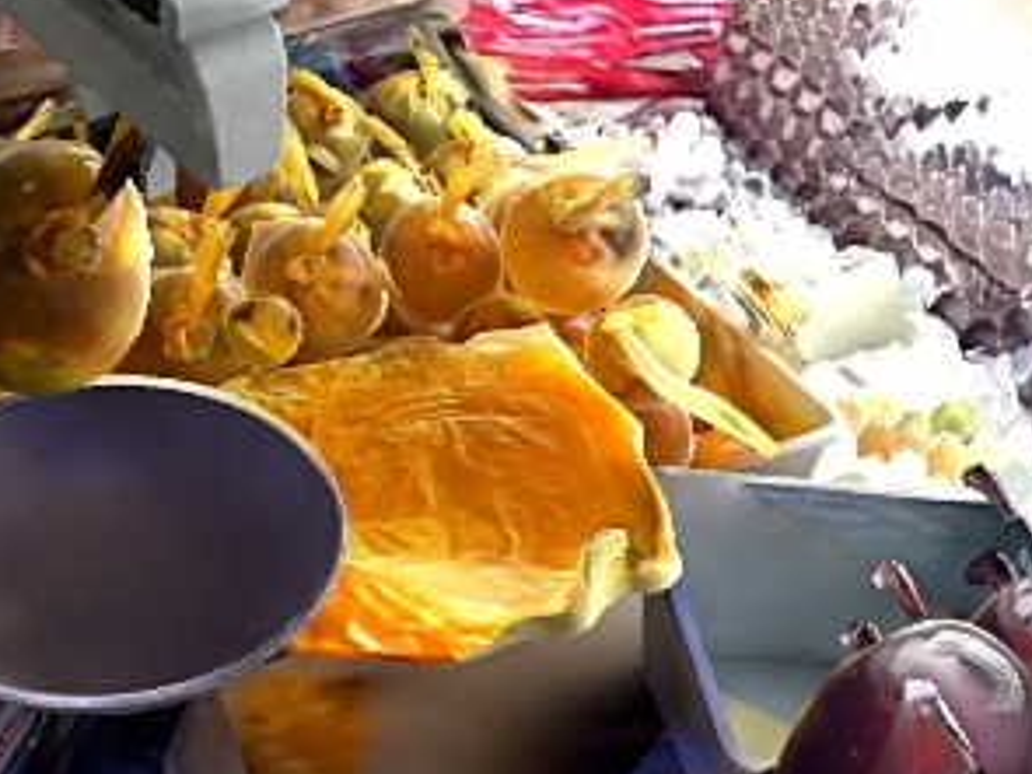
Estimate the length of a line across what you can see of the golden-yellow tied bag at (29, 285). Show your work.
Actual span ~ 13.0 cm
Edges: (24, 140), (34, 394)
Apparent span = sqrt((34 - 24)**2 + (394 - 140)**2) = 254 px
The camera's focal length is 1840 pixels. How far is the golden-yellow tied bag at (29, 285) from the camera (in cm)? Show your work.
Distance = focal length * actual span / apparent span = 1840 * 13.0 / 254 = 94.2 cm
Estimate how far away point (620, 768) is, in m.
1.395
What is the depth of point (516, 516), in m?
1.318
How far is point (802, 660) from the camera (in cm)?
150.0
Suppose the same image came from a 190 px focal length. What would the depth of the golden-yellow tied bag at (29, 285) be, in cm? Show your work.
Distance = focal length * actual span / apparent span = 190 * 13.0 / 254 = 9.7 cm
